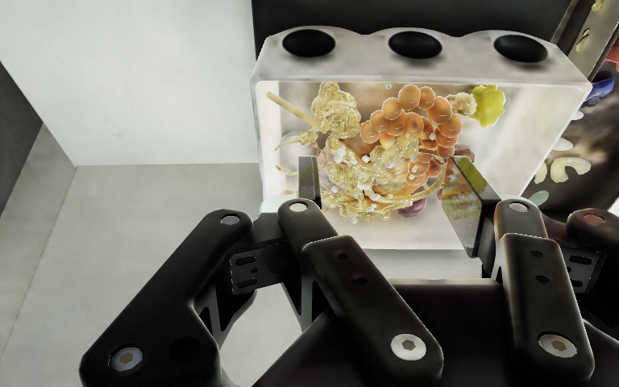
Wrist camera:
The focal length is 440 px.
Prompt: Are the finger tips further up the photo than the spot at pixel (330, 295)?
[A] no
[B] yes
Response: B

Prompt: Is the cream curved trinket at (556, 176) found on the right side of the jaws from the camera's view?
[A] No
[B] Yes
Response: B

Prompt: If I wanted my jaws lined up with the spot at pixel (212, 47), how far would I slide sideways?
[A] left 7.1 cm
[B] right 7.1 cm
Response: A

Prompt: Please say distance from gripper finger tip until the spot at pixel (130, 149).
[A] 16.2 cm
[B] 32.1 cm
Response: A

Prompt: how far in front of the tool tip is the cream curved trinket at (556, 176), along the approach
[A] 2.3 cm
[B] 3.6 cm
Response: B

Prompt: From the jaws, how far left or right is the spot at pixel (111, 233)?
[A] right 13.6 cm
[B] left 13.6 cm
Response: B

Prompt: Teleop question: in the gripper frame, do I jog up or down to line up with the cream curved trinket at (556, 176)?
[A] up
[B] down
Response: B

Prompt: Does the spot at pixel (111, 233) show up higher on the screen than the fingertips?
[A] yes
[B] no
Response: B

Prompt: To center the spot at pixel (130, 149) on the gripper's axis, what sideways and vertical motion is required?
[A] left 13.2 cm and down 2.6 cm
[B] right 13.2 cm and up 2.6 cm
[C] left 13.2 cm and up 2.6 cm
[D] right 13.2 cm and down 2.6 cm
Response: A

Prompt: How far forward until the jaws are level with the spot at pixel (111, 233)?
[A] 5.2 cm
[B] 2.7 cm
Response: A

